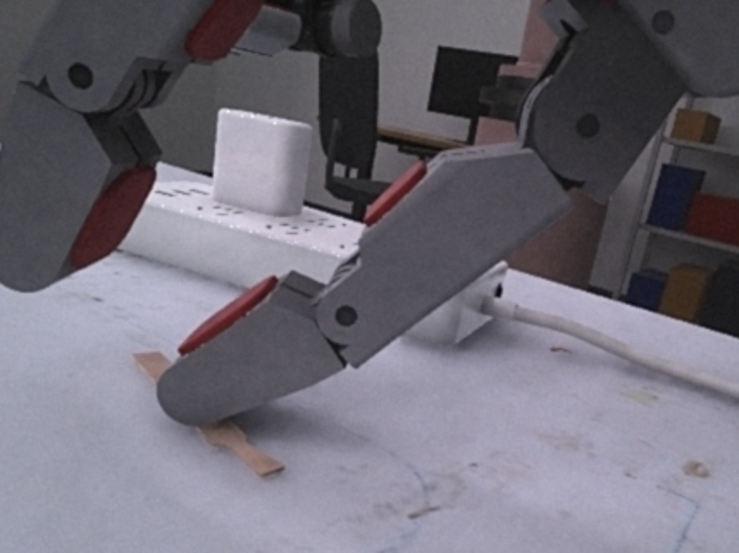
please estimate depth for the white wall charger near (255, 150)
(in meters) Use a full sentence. The estimated depth of the white wall charger near (255, 150) from the camera is 0.373 m.
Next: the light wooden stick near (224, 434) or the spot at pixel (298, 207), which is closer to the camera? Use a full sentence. Between the light wooden stick near (224, 434) and the spot at pixel (298, 207), the one that comes first in depth is the light wooden stick near (224, 434).
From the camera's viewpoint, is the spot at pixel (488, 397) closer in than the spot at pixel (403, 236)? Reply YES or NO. NO
